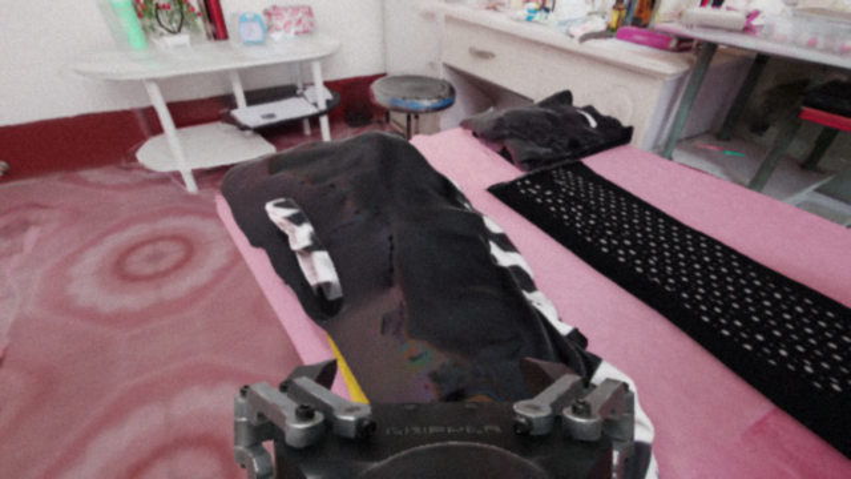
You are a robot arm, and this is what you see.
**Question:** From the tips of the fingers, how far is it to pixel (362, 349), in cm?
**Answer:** About 13.7 centimetres

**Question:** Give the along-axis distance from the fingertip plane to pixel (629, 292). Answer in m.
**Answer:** About 0.274 metres

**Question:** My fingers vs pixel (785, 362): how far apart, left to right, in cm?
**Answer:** Right 38.7 centimetres

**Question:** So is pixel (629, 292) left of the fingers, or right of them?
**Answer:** Right

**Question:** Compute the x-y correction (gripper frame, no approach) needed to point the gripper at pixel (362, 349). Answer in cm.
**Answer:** Left 5.2 centimetres, down 3.0 centimetres

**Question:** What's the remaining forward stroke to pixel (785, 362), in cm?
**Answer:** About 18.8 centimetres

